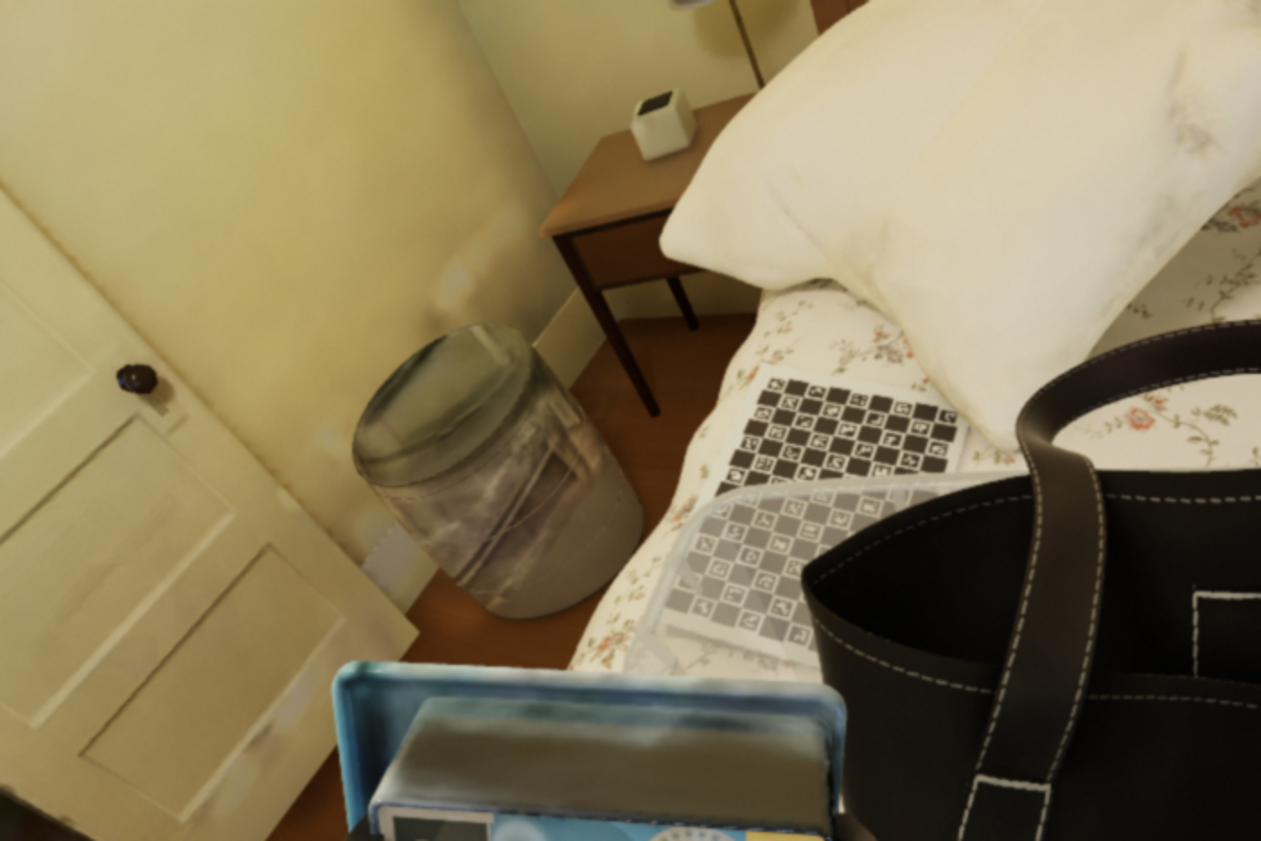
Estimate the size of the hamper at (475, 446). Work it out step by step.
True size ~ 65.8 cm
Opposite edges: (406, 359), (593, 594)
Apparent size = sqrt((593 - 406)**2 + (594 - 359)**2) = 300 px
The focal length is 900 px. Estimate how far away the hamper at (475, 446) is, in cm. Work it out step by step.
Depth = focal length * true size / apparent size = 900 * 65.8 / 300 = 197.4 cm
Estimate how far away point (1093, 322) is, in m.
0.700
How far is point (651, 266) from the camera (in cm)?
195.9
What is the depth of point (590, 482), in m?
1.835
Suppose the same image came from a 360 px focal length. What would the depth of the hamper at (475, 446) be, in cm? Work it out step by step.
Depth = focal length * true size / apparent size = 360 * 65.8 / 300 = 79.0 cm
